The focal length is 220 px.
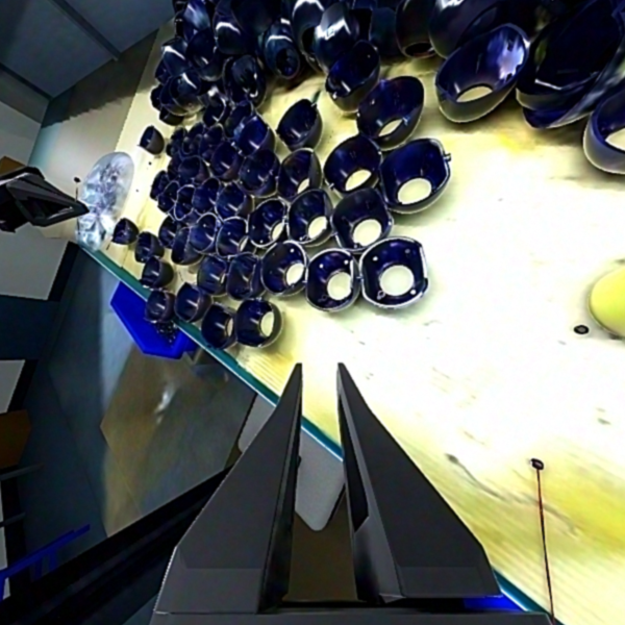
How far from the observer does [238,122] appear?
36.9cm

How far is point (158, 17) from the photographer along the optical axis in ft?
2.159

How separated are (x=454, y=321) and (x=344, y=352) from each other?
4.31 inches

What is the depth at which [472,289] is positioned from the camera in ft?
0.628

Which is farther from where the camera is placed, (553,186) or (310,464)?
(310,464)

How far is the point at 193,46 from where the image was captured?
13.80 inches

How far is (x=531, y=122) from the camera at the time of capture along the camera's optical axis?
17.5 centimetres

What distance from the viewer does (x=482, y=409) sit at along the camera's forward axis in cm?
17.9

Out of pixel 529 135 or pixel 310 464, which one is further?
pixel 310 464

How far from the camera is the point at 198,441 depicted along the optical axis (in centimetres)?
137.6

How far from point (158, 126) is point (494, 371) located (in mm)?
880

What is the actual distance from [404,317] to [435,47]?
0.868ft

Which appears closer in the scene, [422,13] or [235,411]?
[422,13]

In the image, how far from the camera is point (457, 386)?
18.8cm

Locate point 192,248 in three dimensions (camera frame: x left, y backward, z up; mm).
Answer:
(200, -360, 108)

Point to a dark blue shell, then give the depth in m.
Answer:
[179,253], 0.396 m

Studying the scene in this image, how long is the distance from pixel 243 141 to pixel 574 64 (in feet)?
1.225

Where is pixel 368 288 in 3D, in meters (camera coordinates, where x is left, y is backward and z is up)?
(-0.057, -0.221, 0.026)
